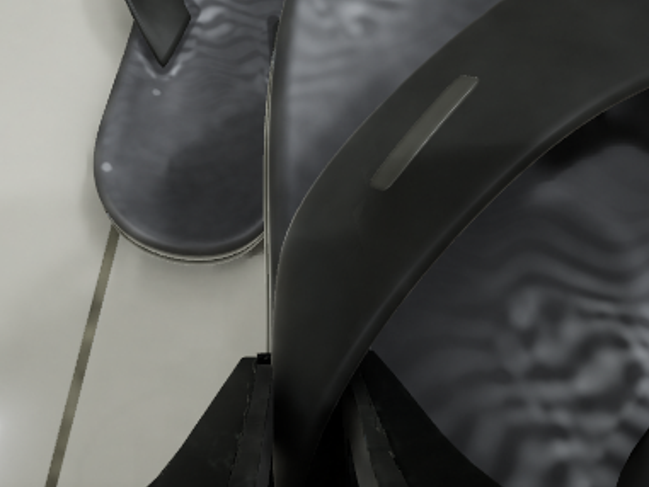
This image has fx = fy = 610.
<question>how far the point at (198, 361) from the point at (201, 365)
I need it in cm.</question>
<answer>0.2 cm.</answer>
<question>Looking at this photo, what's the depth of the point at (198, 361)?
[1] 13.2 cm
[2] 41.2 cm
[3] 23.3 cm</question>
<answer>3</answer>
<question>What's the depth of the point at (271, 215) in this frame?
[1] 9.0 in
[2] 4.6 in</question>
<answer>2</answer>
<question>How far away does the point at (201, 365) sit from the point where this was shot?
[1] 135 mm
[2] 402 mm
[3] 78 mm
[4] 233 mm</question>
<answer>4</answer>
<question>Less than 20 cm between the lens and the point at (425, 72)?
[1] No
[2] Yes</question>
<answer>2</answer>
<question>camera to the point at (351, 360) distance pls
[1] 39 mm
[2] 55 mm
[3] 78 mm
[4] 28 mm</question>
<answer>3</answer>
